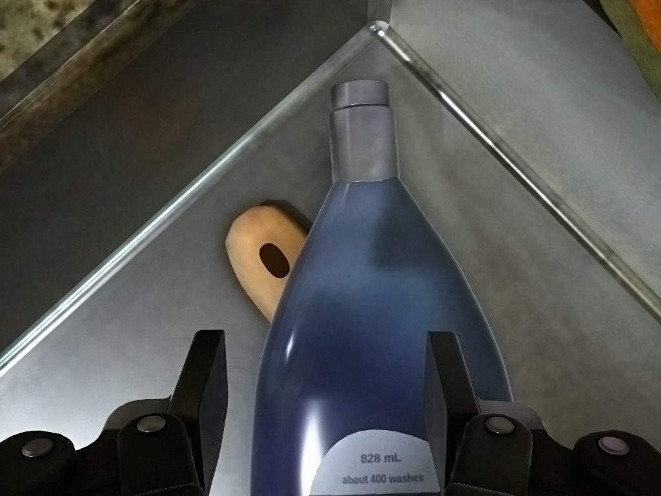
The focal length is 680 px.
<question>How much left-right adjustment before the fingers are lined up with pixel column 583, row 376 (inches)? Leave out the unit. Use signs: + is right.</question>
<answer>+4.7</answer>
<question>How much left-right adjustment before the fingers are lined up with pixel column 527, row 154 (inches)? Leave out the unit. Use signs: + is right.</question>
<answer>+3.6</answer>
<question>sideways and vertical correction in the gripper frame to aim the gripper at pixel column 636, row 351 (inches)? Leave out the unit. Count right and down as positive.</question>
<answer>+5.7, +2.8</answer>
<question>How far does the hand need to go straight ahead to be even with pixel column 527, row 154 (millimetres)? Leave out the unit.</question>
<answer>159</answer>
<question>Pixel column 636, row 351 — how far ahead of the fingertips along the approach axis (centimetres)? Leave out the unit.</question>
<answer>13.3</answer>
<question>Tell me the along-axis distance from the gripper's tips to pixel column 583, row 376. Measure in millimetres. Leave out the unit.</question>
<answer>131</answer>
